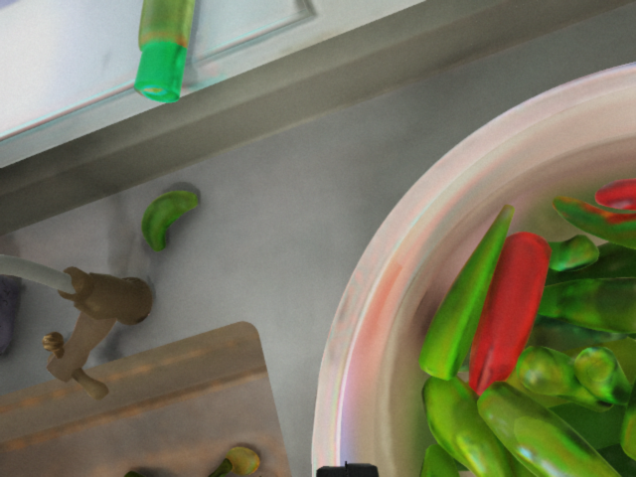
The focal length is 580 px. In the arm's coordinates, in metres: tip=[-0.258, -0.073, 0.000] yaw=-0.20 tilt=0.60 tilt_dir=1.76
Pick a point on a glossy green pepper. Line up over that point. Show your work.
Glossy green pepper: pixel (566, 456)
Going straight down, the gripper lands at: (381, 439)
Gap right in the picture ≈ 0.069 m
Gap up in the picture ≈ -0.004 m
Picture right, in the arm's axes = (cos(yaw), sin(yaw)) = (cos(-0.20), sin(-0.20)) = (0.980, -0.199)
Picture up, in the arm's axes = (-sin(yaw), cos(yaw)) = (0.199, 0.980)
Move = gap right · picture right + gap up · picture up = 0.069 · (0.980, -0.199) + (-0.004) · (0.199, 0.980) = (0.067, -0.018) m
New position = tip + move = (-0.258, -0.073) + (0.067, -0.018) = (-0.191, -0.091) m
Length of the move = √(0.067² + (-0.018)²) = 0.069 m
Lined up before the move (within 0.02 m)? 0.069 ≥ 0.02, so no
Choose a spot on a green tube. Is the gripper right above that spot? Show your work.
Green tube: pixel (156, 27)
Going straight down, the gripper lands at: (381, 439)
Gap right in the picture ≈ -0.100 m
Gap up in the picture ≈ 0.192 m
Picture right, in the arm's axes = (cos(yaw), sin(yaw)) = (cos(-0.20), sin(-0.20)) = (0.980, -0.199)
Picture up, in the arm's axes = (-sin(yaw), cos(yaw)) = (0.199, 0.980)
Move = gap right · picture right + gap up · picture up = -0.100 · (0.980, -0.199) + 0.192 · (0.199, 0.980) = (-0.060, 0.208) m
New position = tip + move = (-0.258, -0.073) + (-0.060, 0.208) = (-0.318, 0.135) m
Length of the move = √((-0.060)² + 0.208²) = 0.216 m
Lined up (within 0.02 m)? 0.216 ≥ 0.02, so no
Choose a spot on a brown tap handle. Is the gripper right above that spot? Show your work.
Brown tap handle: pixel (97, 390)
Going straight down, the gripper lands at: (381, 439)
Gap right in the picture ≈ -0.168 m
Gap up in the picture ≈ 0.019 m
Picture right, in the arm's axes = (cos(yaw), sin(yaw)) = (cos(-0.20), sin(-0.20)) = (0.980, -0.199)
Picture up, in the arm's axes = (-sin(yaw), cos(yaw)) = (0.199, 0.980)
Move = gap right · picture right + gap up · picture up = -0.168 · (0.980, -0.199) + 0.019 · (0.199, 0.980) = (-0.161, 0.052) m
New position = tip + move = (-0.258, -0.073) + (-0.161, 0.052) = (-0.419, -0.021) m
Length of the move = √((-0.161)² + 0.052²) = 0.169 m
Lined up (within 0.02 m)? 0.169 ≥ 0.02, so no
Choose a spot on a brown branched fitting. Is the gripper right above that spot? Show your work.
Brown branched fitting: pixel (134, 299)
Going straight down, the gripper lands at: (381, 439)
Gap right in the picture ≈ -0.154 m
Gap up in the picture ≈ 0.071 m
Picture right, in the arm's axes = (cos(yaw), sin(yaw)) = (cos(-0.20), sin(-0.20)) = (0.980, -0.199)
Picture up, in the arm's axes = (-sin(yaw), cos(yaw)) = (0.199, 0.980)
Move = gap right · picture right + gap up · picture up = -0.154 · (0.980, -0.199) + 0.071 · (0.199, 0.980) = (-0.137, 0.100) m
New position = tip + move = (-0.258, -0.073) + (-0.137, 0.100) = (-0.395, 0.027) m
Length of the move = √((-0.137)² + 0.100²) = 0.170 m
Lined up (within 0.02 m)? 0.170 ≥ 0.02, so no
